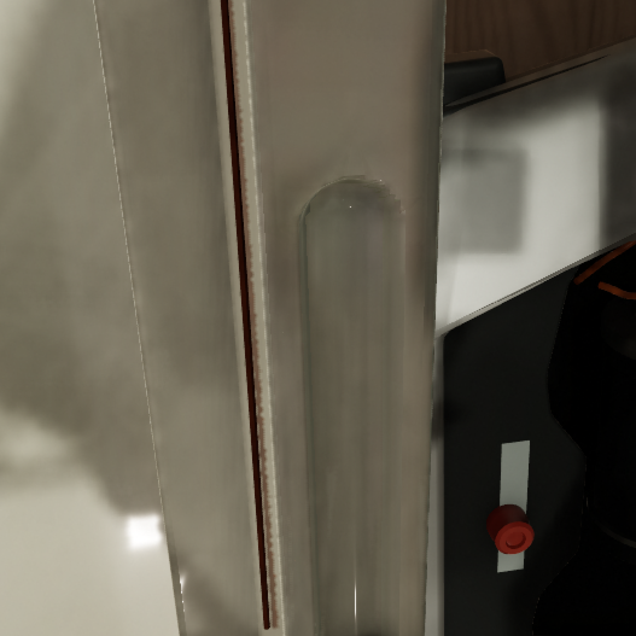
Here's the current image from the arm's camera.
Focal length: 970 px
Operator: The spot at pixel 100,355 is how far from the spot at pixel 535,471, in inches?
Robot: about 11.8 inches
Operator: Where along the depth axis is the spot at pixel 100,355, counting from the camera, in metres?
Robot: about 0.314 metres
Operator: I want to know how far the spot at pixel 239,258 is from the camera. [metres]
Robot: about 0.113 metres
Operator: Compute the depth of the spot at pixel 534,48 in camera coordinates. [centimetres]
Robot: about 70.5 centimetres
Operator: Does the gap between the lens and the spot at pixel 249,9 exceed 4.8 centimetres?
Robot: yep
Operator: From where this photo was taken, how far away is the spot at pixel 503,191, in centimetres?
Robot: about 46.7 centimetres
